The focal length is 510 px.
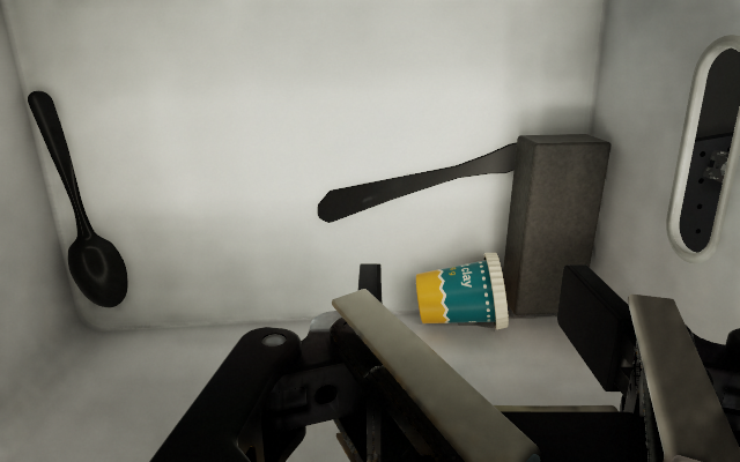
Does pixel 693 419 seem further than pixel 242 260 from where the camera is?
No

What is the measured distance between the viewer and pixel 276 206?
0.34 metres

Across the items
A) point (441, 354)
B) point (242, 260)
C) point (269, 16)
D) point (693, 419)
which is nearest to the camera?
point (693, 419)

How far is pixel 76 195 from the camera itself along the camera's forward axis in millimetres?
328

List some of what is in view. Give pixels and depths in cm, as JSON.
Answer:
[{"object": "black plastic knife", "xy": [348, 202], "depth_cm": 34.5}, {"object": "teal yellow clay tub", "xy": [435, 292], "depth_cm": 33.9}, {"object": "black plastic spoon", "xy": [93, 258], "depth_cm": 33.4}, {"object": "dark gray eraser", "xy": [569, 185], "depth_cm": 32.0}]

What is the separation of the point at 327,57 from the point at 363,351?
24.6cm

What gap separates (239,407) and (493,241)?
29.7cm

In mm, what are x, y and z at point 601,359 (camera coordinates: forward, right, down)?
(137, 62, 35)

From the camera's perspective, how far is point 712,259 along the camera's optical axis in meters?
0.24

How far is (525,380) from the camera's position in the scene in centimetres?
30.4

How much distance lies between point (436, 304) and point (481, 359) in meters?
0.04

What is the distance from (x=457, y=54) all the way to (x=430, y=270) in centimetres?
14.9

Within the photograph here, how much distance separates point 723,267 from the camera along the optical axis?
23.8cm

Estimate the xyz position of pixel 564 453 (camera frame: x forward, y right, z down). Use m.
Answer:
(0.085, 0.033, 0.037)

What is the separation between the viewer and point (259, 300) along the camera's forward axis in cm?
36.6

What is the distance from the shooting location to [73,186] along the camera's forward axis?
325 mm

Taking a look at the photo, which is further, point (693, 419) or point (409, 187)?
point (409, 187)

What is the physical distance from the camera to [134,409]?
28.7cm
